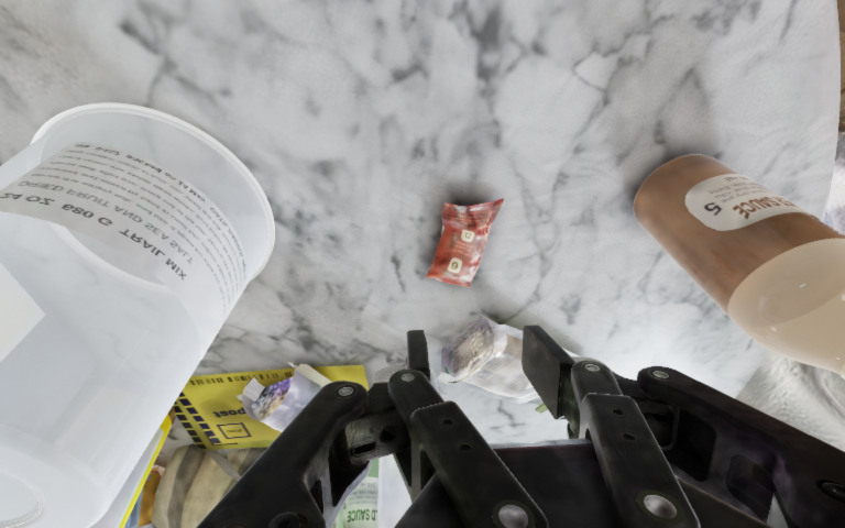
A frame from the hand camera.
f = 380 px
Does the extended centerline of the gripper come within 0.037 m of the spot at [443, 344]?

No

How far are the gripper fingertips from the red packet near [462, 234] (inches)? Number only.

2.8

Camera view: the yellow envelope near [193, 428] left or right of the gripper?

left

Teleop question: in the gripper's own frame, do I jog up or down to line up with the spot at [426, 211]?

up

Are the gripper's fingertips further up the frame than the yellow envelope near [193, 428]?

Yes

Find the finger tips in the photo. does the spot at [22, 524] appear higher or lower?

Lower

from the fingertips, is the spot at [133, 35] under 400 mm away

Yes

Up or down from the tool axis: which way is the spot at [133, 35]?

up

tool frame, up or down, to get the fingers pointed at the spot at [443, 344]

down

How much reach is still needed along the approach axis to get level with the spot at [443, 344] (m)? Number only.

0.115

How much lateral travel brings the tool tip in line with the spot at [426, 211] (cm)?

1.5 left

